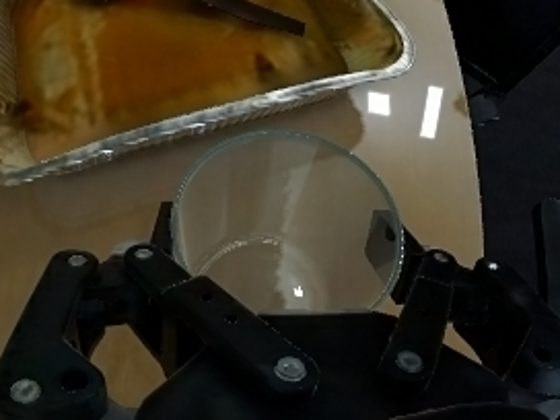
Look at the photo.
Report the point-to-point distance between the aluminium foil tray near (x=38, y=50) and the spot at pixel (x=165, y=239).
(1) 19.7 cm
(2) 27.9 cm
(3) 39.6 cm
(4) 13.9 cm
2
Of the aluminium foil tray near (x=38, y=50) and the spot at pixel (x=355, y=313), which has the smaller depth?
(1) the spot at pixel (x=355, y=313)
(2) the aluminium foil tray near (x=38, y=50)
1
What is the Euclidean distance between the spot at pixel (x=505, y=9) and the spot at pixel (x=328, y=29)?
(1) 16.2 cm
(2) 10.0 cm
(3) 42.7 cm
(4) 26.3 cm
3
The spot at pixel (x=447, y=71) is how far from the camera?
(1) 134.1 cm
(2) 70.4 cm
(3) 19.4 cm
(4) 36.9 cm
4
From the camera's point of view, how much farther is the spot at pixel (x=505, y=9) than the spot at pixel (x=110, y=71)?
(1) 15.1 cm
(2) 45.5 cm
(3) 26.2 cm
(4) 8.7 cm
3
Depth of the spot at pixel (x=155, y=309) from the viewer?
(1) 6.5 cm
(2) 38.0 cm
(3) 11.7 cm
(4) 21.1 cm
3
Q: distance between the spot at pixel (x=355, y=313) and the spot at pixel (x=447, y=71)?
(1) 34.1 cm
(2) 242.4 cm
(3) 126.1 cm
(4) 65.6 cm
1
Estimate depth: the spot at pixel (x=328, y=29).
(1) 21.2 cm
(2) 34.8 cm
2
